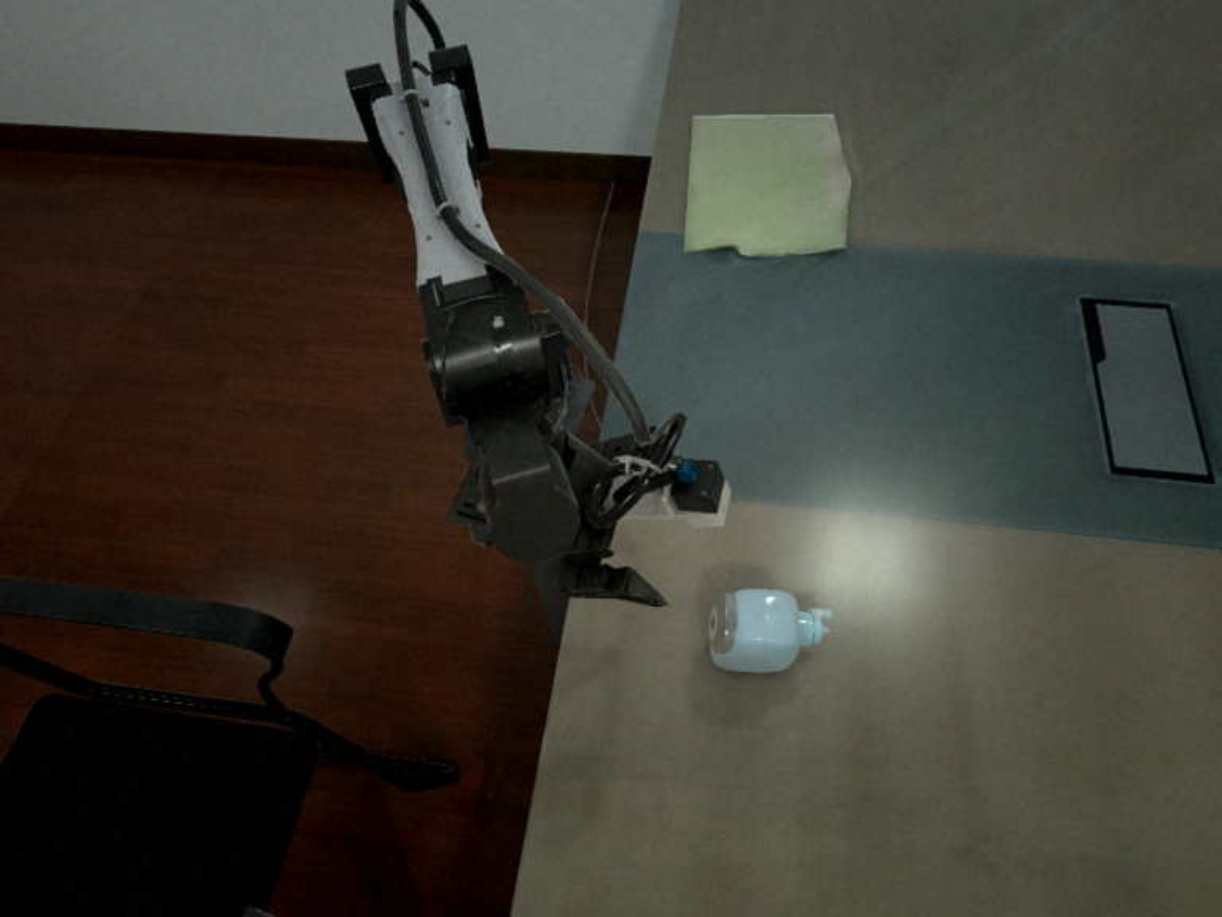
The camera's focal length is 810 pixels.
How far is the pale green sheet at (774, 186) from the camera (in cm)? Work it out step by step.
Actual size ≈ 22.6 cm
Opposite edges: (689, 186), (851, 186)
Apparent size = 851 − 689 = 162 px
Depth = focal length × actual size / apparent size = 810 × 22.6 / 162 = 113.0 cm
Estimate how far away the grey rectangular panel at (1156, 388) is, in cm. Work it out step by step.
Actual size ≈ 10.9 cm
Opposite edges: (1098, 399), (1189, 383)
Apparent size = √((1189 − 1098)² + (399 − 383)²) = 92 px
Depth = focal length × actual size / apparent size = 810 × 10.9 / 92 = 96.0 cm
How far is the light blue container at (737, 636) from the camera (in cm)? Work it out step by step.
Actual size ≈ 10.7 cm
Opposite edges: (709, 631), (828, 631)
Apparent size = 828 − 709 = 119 px
Depth = focal length × actual size / apparent size = 810 × 10.7 / 119 = 72.8 cm
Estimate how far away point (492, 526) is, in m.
0.49
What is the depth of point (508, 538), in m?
0.50
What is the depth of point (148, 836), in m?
1.01
